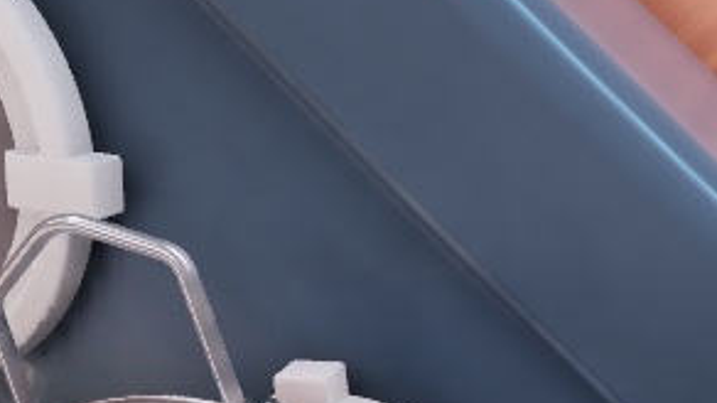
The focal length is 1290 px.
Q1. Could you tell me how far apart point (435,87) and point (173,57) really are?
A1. 0.045 m.

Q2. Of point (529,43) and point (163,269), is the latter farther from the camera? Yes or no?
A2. Yes.

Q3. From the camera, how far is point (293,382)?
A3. 0.197 m.

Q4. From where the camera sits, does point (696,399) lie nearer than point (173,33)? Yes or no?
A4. Yes.

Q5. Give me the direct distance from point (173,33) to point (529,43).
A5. 0.058 m.

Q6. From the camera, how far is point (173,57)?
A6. 0.201 m.

